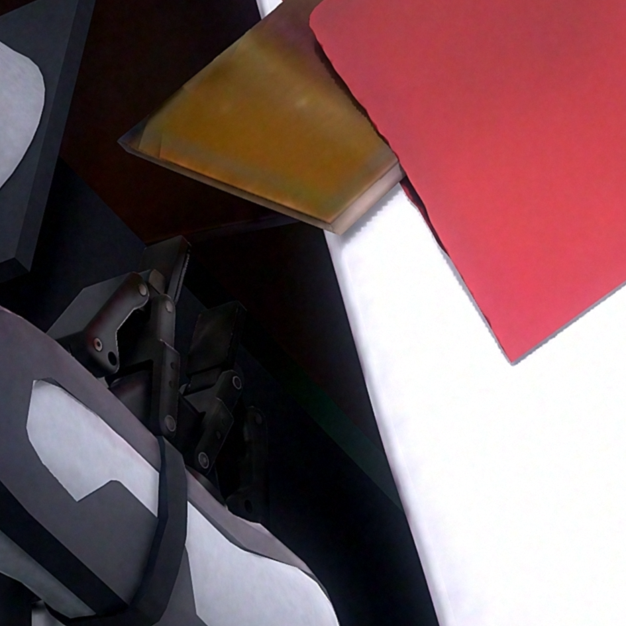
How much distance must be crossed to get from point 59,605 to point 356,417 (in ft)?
3.956

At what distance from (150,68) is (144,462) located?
100.1 centimetres

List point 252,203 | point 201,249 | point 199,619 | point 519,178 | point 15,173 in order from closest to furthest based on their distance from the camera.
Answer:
point 199,619 < point 519,178 < point 15,173 < point 252,203 < point 201,249

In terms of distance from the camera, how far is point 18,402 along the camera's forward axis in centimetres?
75.4

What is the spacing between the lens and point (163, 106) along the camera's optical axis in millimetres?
1292

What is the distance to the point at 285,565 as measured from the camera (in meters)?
0.888

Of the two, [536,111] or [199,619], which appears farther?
[536,111]

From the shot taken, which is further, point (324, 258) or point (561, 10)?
point (324, 258)

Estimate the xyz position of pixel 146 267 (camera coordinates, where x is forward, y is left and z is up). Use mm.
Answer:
(1153, 71, 19)

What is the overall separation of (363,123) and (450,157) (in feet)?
0.214

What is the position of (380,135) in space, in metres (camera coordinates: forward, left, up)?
(1.175, -0.030, 0.078)

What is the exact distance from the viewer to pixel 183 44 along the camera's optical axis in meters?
1.782

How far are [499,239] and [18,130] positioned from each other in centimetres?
34.7

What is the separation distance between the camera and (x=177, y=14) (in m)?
1.801

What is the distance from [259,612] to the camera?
33.75 inches

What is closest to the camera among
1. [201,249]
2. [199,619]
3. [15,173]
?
[199,619]

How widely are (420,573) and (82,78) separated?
42.1cm

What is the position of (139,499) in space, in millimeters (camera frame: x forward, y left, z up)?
(803, 52, -56)

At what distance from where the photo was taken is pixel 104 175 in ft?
5.784

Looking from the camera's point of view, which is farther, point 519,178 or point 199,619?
point 519,178

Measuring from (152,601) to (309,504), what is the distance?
78.9 cm

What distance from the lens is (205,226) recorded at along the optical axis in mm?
1681

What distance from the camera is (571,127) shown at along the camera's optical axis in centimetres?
110.8
